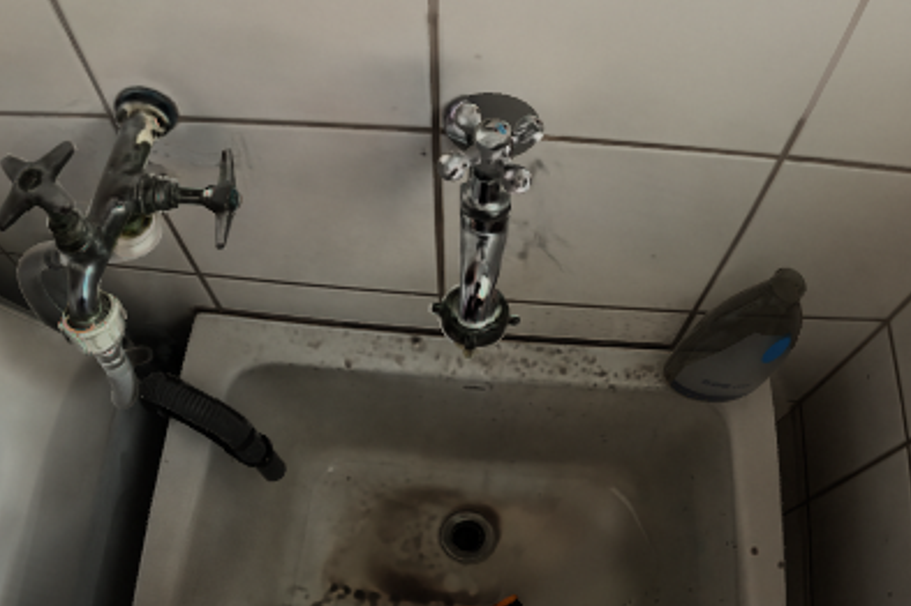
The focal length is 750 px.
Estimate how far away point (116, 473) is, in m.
0.66
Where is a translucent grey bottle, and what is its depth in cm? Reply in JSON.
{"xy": [738, 334], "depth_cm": 49.7}
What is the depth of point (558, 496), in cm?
83.9
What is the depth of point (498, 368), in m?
0.63
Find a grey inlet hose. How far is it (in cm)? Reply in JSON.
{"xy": [91, 343], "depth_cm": 36.7}
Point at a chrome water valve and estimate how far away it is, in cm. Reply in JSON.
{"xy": [84, 250], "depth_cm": 35.4}
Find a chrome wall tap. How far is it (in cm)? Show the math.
Pixel: (477, 327)
Opposite edges: (464, 183), (476, 353)
Size in pixels = √((476 - 464)² + (353 - 183)²) = 170 px
Physical size ≈ 8.2 cm
Distance = focal length · physical size / size in pixels = 750 · 8.2 / 170 = 36.2 cm
